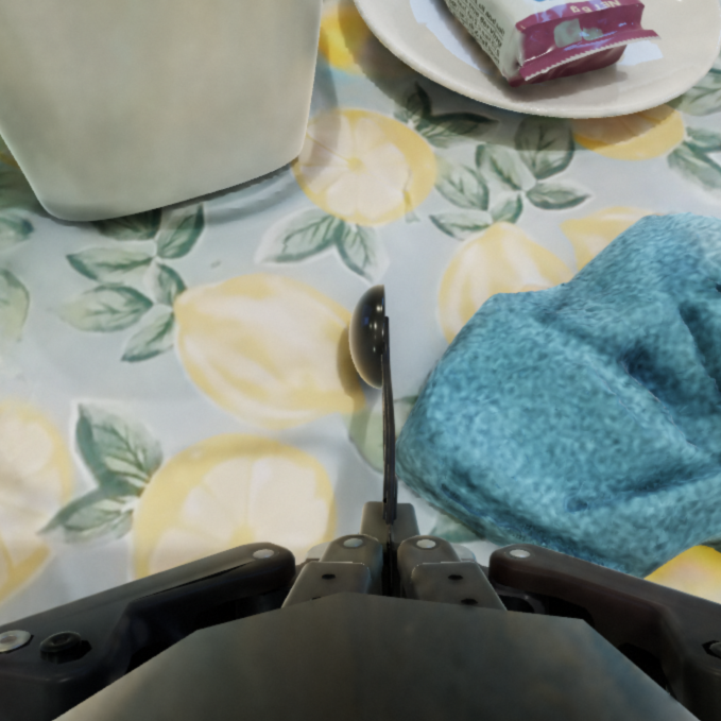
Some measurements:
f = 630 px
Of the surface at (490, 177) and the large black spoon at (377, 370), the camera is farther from the surface at (490, 177).
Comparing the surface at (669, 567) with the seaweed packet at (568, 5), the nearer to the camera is the surface at (669, 567).
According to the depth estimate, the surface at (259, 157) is 30 cm from the camera.
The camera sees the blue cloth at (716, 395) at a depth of 22 cm.
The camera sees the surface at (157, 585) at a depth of 11 cm.
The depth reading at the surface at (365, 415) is 26 cm.
